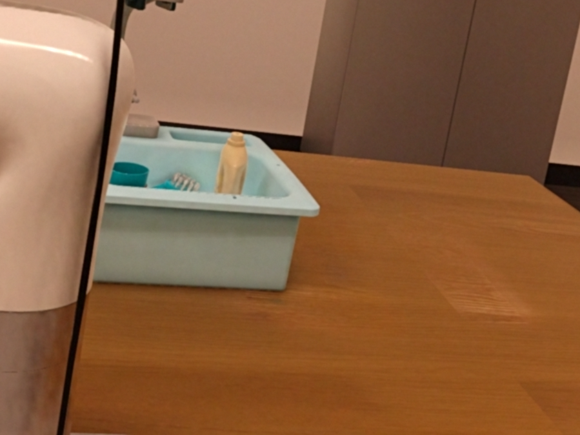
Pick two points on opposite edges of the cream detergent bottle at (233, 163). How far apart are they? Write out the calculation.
Physical span ≈ 2.9 cm
Edge pixels: (220, 161), (247, 166)
Apparent span = √((247 − 220)² + (166 − 161)²) = 27 px
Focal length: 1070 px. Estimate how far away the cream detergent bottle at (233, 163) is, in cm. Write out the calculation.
Distance from the camera = focal length × physical span ÷ apparent span = 1070 × 2.9 ÷ 27 = 114.9 cm
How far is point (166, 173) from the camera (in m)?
1.217
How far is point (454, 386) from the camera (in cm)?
95.3
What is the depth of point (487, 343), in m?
1.061
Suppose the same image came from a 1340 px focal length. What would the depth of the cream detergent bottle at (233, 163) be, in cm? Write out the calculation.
Distance from the camera = focal length × physical span ÷ apparent span = 1340 × 2.9 ÷ 27 = 143.9 cm
